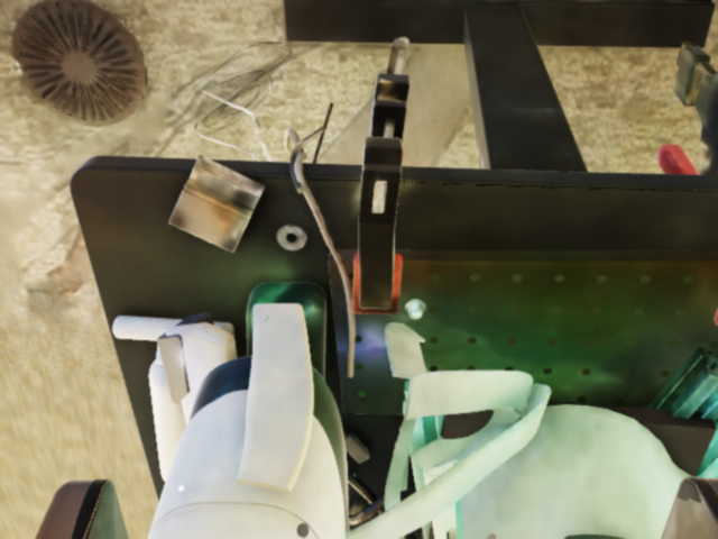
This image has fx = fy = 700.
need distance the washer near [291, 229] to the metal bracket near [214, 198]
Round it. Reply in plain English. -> The distance from the washer near [291, 229] to the metal bracket near [214, 198] is 5 cm.
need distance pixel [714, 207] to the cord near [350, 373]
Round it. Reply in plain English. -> The distance from pixel [714, 207] to the cord near [350, 373] is 25 cm.
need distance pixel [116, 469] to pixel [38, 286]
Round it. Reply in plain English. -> The distance from pixel [116, 469] to pixel [38, 286] is 56 cm.
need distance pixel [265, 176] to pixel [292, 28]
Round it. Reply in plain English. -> The distance from pixel [265, 176] to pixel [292, 28] is 69 cm.
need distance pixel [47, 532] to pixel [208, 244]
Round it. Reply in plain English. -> The distance from pixel [47, 532] to pixel [208, 244] is 38 cm.
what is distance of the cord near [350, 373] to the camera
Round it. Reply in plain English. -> The photo places the cord near [350, 373] at a depth of 48 cm.
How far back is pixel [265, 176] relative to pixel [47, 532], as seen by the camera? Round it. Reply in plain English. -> The depth gap between pixel [47, 532] and the farther pixel [265, 176] is 34 cm.
